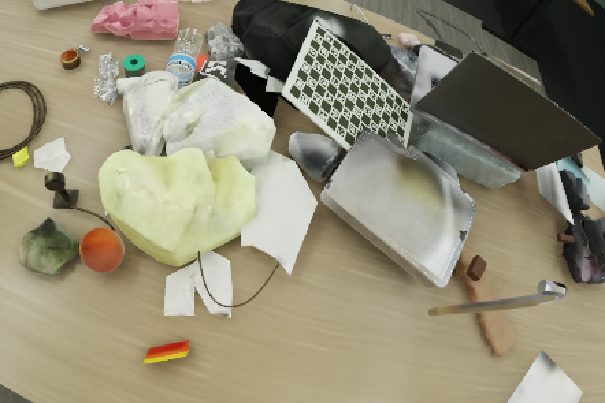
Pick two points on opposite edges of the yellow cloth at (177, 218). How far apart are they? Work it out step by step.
True size ≈ 18.3 cm
Opposite edges: (176, 151), (179, 266)
Size in the image = √((179 - 176)² + (266 - 151)²) = 115 px
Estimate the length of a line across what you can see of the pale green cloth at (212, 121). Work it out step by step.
True size ≈ 20.8 cm
Opposite edges: (162, 112), (274, 134)
Size in the image = √((274 - 162)² + (134 - 112)²) = 114 px
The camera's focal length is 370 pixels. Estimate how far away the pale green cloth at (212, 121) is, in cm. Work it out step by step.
Depth = focal length × true size / size in the image = 370 × 20.8 / 114 = 67.5 cm
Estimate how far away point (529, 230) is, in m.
0.80
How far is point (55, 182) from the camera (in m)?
0.53
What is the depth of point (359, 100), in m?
0.71
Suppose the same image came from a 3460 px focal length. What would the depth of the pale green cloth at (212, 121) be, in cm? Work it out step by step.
Depth = focal length × true size / size in the image = 3460 × 20.8 / 114 = 631.3 cm
